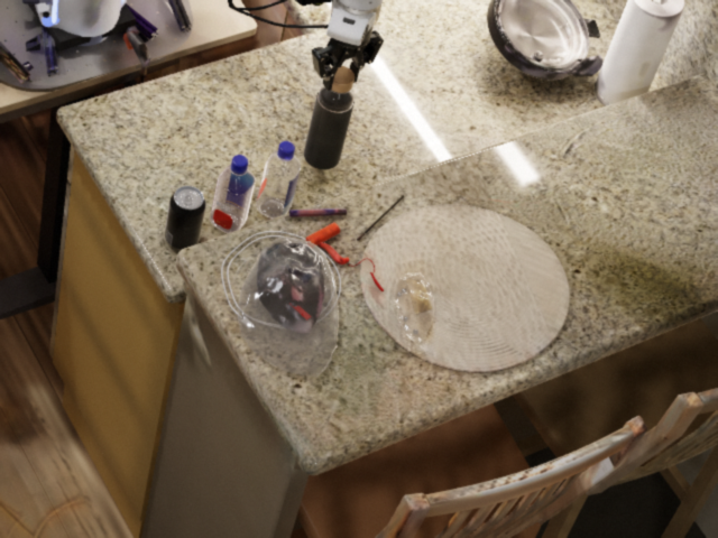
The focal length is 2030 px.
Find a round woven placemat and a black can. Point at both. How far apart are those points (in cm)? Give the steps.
Round woven placemat: pixel (476, 271), depth ≈ 370.4 cm
Black can: pixel (191, 212), depth ≈ 367.8 cm
Offset across the image ≈ 52.9 cm
Depth offset = 370.4 − 367.8 = 2.6 cm
Distance = √(offset across the image² + depth offset²) = √(52.9² + 2.6²) = 53.0 cm
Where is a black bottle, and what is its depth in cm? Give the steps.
Pixel: (330, 103)
Opposite edges: (310, 121), (347, 130)
Apparent span = √((347 − 310)² + (130 − 121)²) = 38 px
Actual span ≈ 7.2 cm
Depth = focal length × actual span / apparent span = 2030 × 7.2 / 38 = 384.6 cm
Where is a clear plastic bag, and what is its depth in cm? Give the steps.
Pixel: (285, 296)
Opposite edges: (239, 300), (338, 311)
Apparent span = √((338 − 239)² + (311 − 300)²) = 100 px
Actual span ≈ 17.6 cm
Depth = focal length × actual span / apparent span = 2030 × 17.6 / 100 = 357.3 cm
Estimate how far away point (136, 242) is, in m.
3.769
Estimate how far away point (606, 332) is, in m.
3.679
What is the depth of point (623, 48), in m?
4.065
